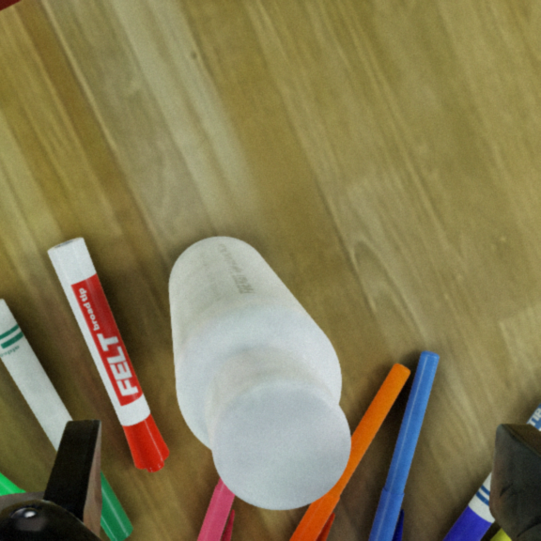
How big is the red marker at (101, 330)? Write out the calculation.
Actual size ~ 9.3 cm
Endpoints: (64, 242), (140, 421)
Size in pixels = sqrt((140 - 64)**2 + (421 - 242)**2) = 194 px
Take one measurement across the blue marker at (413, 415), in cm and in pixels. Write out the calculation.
Actual size ~ 7.5 cm
Endpoints: (392, 492), (431, 351)
Size in pixels = sqrt((431 - 392)**2 + (492 - 351)**2) = 146 px
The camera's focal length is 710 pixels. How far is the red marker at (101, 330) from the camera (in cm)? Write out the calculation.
Depth = focal length * actual size / size in pixels = 710 * 9.3 / 194 = 34.0 cm
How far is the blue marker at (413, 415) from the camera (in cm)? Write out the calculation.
Depth = focal length * actual size / size in pixels = 710 * 7.5 / 146 = 36.5 cm
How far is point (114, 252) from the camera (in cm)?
34.0
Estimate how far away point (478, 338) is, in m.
0.353
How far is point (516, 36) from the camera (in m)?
0.325
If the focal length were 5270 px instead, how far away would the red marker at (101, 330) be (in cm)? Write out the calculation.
Depth = focal length * actual size / size in pixels = 5270 * 9.3 / 194 = 252.6 cm
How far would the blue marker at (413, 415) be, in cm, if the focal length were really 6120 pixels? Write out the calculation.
Depth = focal length * actual size / size in pixels = 6120 * 7.5 / 146 = 314.4 cm
